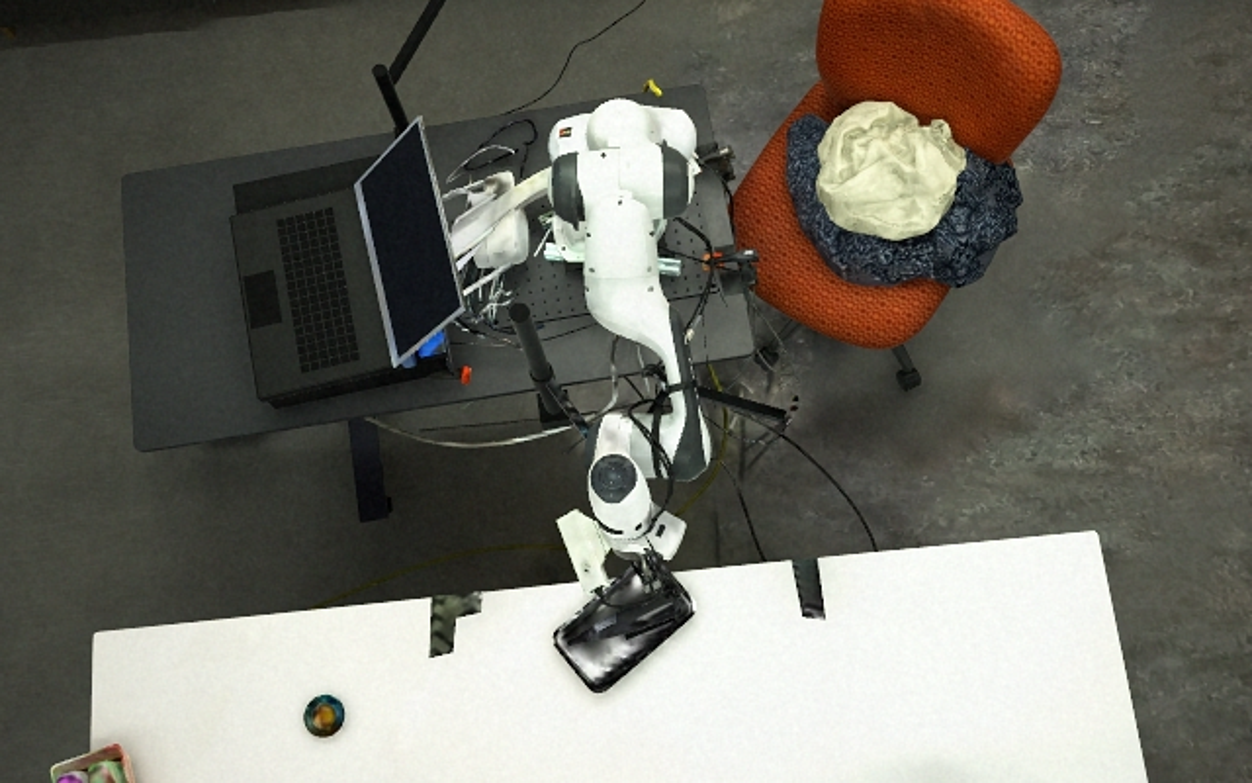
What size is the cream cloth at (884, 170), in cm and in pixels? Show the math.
Real span ≈ 30.7 cm
Edges: (818, 149), (954, 194)
Apparent span = sqrt((954 - 818)^2 + (194 - 149)^2) = 143 px
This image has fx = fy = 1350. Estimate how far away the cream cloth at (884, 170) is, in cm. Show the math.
Distance from the camera = focal length * real span / apparent span = 1350 * 30.7 / 143 = 289.8 cm
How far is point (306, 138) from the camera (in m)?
3.628
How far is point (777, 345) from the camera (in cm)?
329.8
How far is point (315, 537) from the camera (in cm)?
330.7
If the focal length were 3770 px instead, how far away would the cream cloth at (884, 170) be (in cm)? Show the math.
Distance from the camera = focal length * real span / apparent span = 3770 * 30.7 / 143 = 809.4 cm
